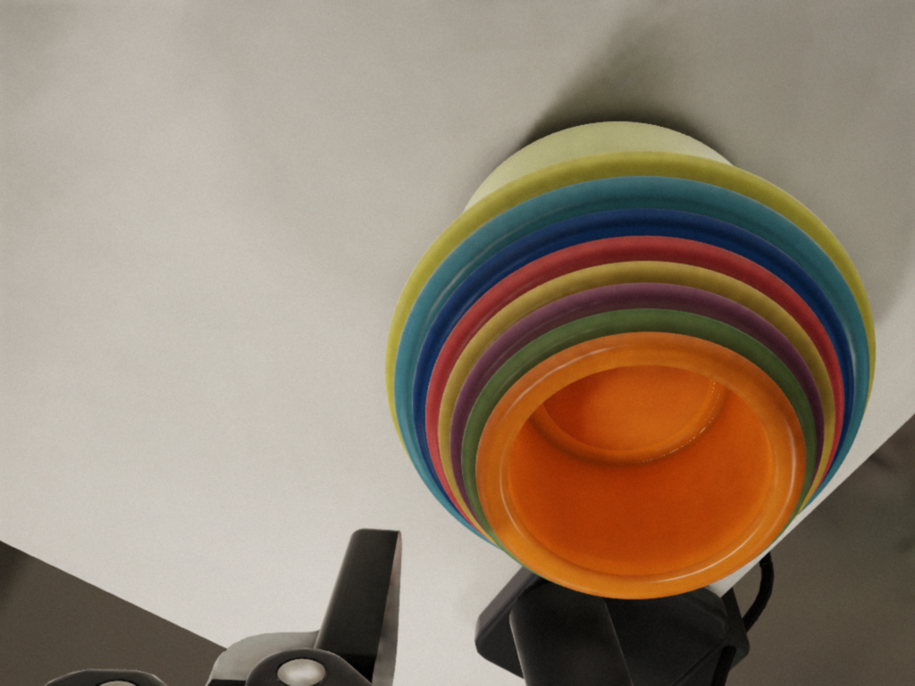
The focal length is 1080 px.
I'm aiming for the point at (50, 54): left or right from here? Answer in a sentence. With the gripper as reference, the point at (50, 54) sits to the left.
What's the end-effector-frame vertical offset between the gripper's line and the orange stacking cup at (591, 435), in mm? Answer in a sentence. In the gripper's own frame, the orange stacking cup at (591, 435)'s up/down displacement from the approach line is 11 millimetres up.
in my own camera frame should I move up or down so I'm pointing straight at the point at (50, 54)
Answer in a sentence. Per the wrist feed, pointing the jaws at the point at (50, 54) needs a move up.
Teleop check — nudging the hand 20 millimetres forward, would it still be short of the orange stacking cup at (591, 435)? yes
Verify: TCP axis passes within 50 millimetres of the point at (171, 528). no
How far would my fingertips travel in a straight line to get to the point at (792, 308), in mm? Answer in a sentence. The Euclidean distance from the gripper fingertips to the point at (792, 308) is 45 millimetres.
After a 60 millimetres push forward along its pointing axis, is the end effector still shy of the point at (171, 528)? yes
